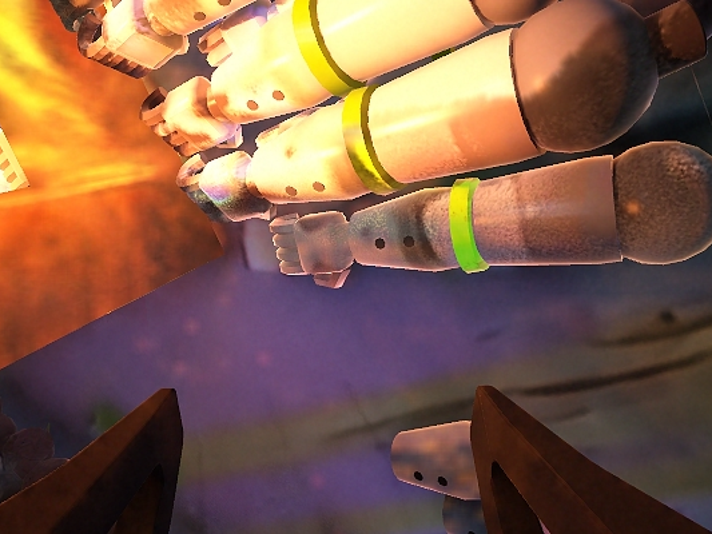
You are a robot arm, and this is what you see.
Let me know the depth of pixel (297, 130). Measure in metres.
0.177 metres.

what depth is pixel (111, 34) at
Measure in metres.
0.193 metres.

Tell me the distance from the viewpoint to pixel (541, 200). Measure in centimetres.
17.5 centimetres.

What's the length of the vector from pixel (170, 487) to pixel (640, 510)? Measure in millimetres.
80 millimetres.

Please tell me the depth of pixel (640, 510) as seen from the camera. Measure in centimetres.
7.0 centimetres.

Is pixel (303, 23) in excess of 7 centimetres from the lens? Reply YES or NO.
YES.

